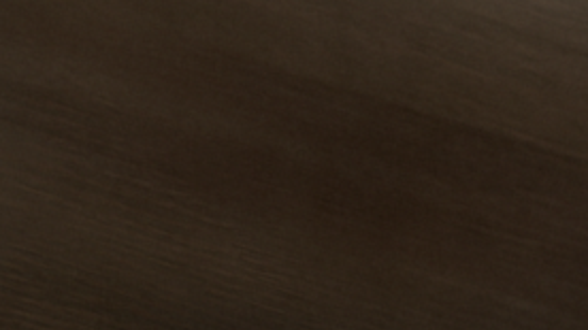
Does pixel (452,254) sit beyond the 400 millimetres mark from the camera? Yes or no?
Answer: No.
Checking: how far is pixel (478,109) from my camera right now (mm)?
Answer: 213
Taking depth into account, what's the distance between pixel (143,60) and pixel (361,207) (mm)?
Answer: 73
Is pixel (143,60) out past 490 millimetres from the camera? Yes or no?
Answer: No.
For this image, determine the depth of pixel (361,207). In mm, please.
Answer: 220
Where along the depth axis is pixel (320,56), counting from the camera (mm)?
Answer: 215
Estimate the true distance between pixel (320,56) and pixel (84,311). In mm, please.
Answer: 101
